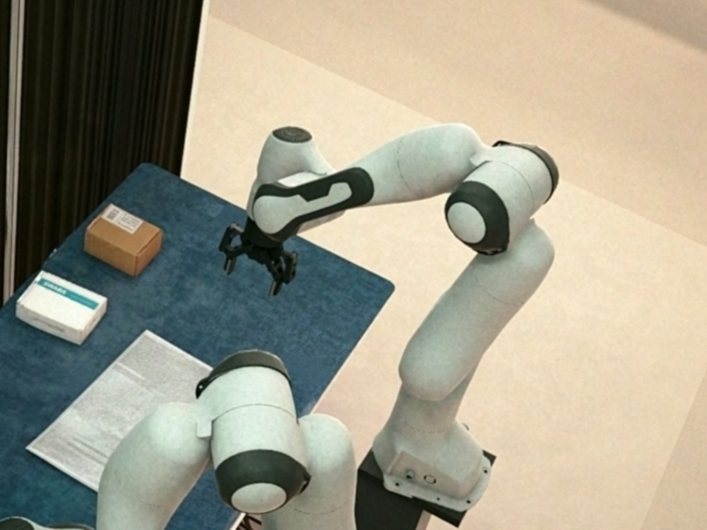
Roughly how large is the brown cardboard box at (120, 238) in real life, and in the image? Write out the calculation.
True size ~ 14.1 cm
Endpoints: (90, 223), (154, 256)
Apparent size = sqrt((154 - 90)**2 + (256 - 223)**2) = 72 px
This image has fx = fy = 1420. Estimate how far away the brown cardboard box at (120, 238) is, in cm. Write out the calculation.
Depth = focal length * true size / apparent size = 1420 * 14.1 / 72 = 278.1 cm
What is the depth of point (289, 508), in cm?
187.7
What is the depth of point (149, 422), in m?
1.769
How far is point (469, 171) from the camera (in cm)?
217.5
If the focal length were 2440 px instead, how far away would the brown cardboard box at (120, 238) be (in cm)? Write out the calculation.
Depth = focal length * true size / apparent size = 2440 * 14.1 / 72 = 477.8 cm
